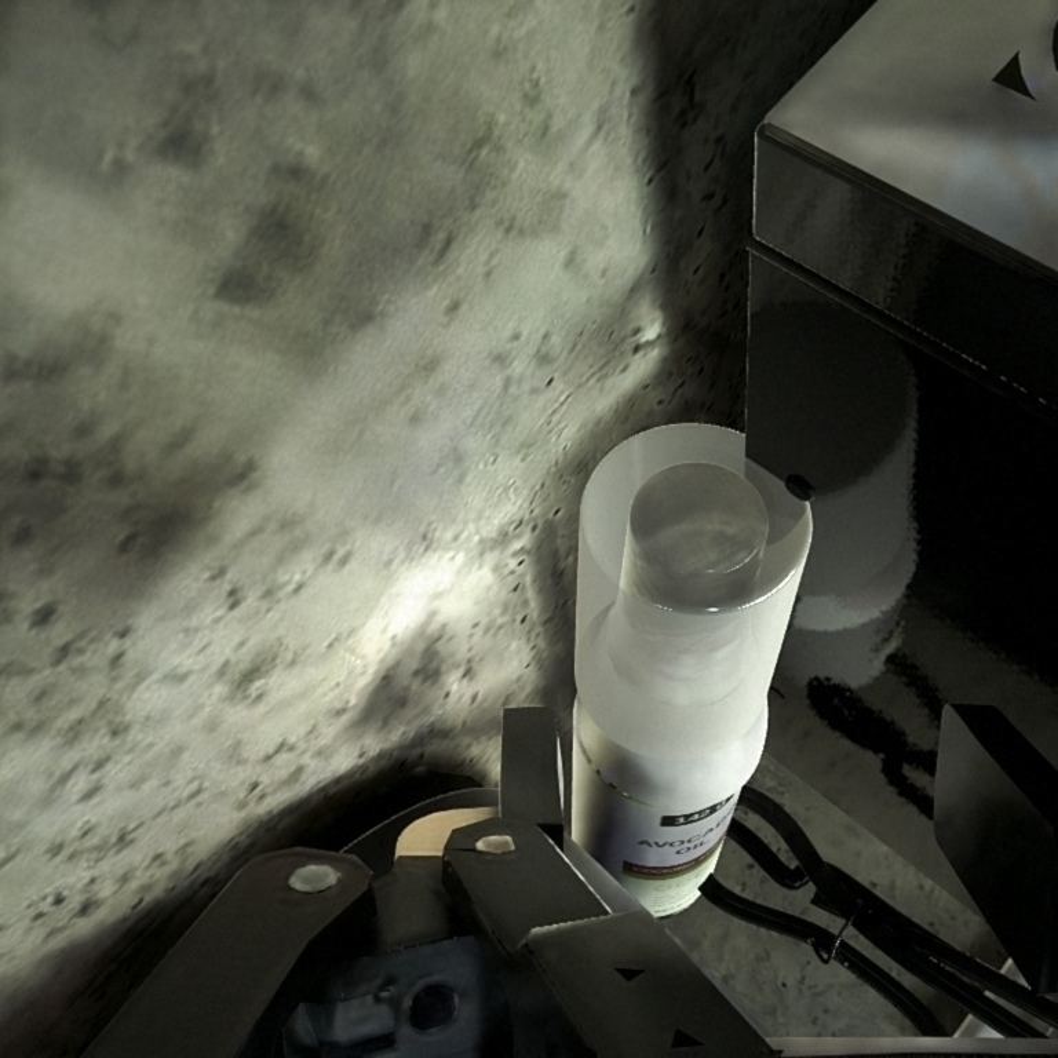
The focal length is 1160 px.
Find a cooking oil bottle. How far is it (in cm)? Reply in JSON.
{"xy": [718, 612], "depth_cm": 23.7}
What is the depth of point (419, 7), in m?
0.141
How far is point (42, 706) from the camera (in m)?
0.164
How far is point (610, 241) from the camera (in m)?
0.209
